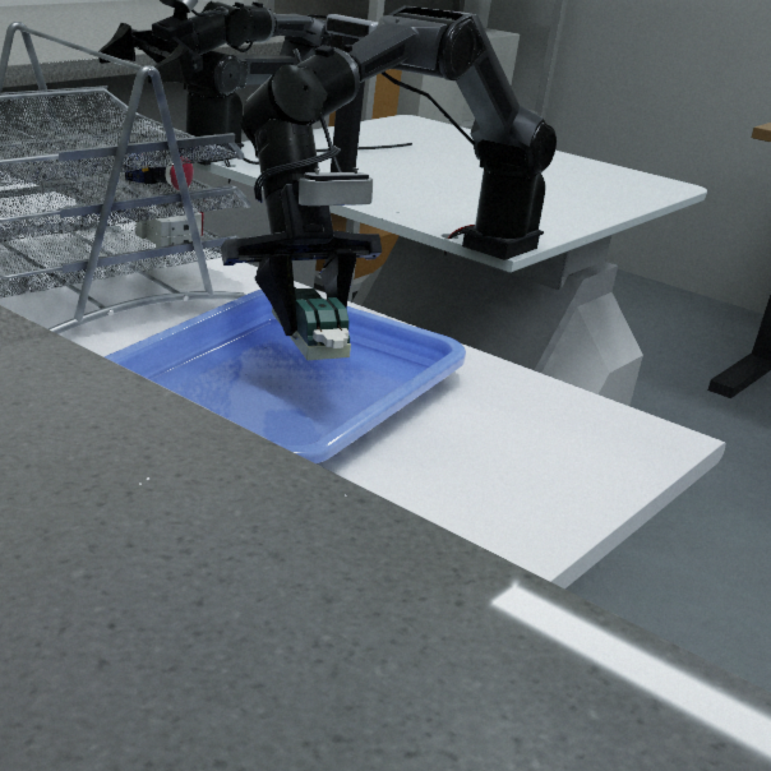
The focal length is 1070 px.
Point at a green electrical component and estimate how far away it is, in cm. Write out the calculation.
Position in the image: (333, 338)
Edges: (297, 323), (349, 323)
Apparent size = 349 - 297 = 52 px
Real size ~ 4.8 cm
Depth = focal length * real size / apparent size = 1070 * 4.8 / 52 = 98.8 cm
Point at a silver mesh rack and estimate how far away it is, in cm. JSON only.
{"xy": [104, 212], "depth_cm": 109.3}
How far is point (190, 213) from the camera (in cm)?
115.9
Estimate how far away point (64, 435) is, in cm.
74.9
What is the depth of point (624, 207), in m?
1.749
